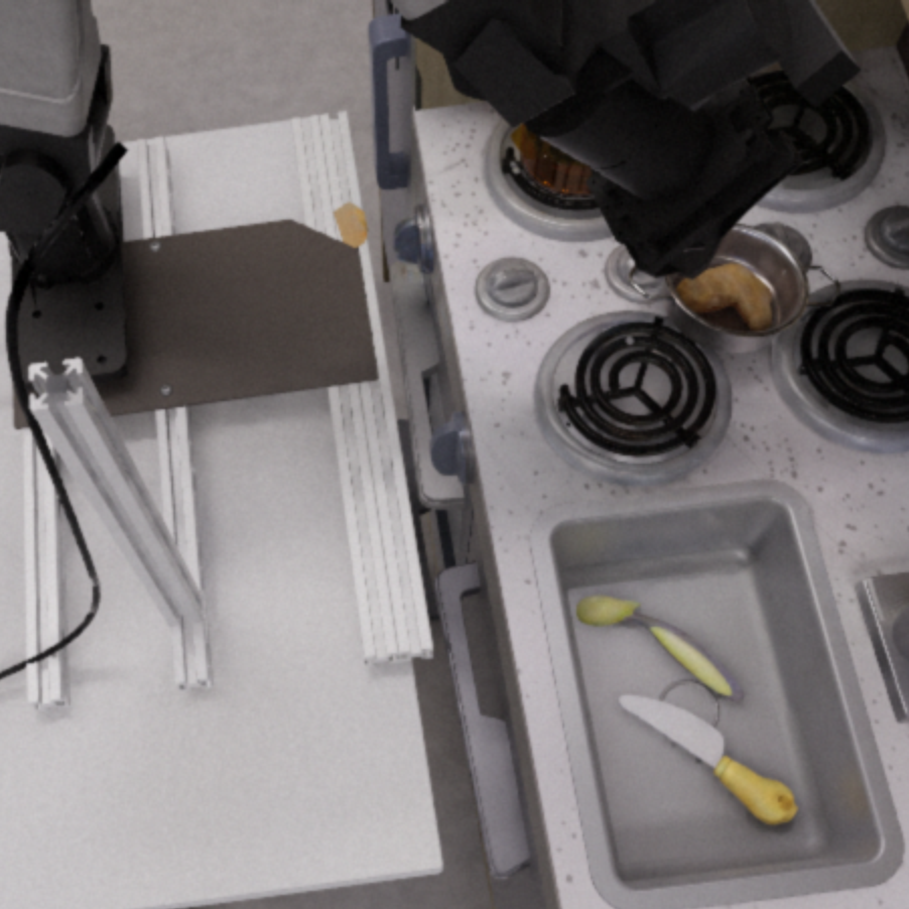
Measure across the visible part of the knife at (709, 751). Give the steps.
True size ≈ 12.2 cm
Edges: (640, 695), (791, 818)
Size in the image = √((791 − 640)² + (818 − 695)²) = 195 px
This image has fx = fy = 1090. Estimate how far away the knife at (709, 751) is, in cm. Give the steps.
Distance = focal length × true size ÷ size in the image = 1090 × 12.2 ÷ 195 = 68.2 cm
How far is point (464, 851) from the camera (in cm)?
124.2
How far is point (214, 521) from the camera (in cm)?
68.4
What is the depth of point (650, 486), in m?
0.732
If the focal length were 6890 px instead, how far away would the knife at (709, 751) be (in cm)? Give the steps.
Distance = focal length × true size ÷ size in the image = 6890 × 12.2 ÷ 195 = 431.1 cm
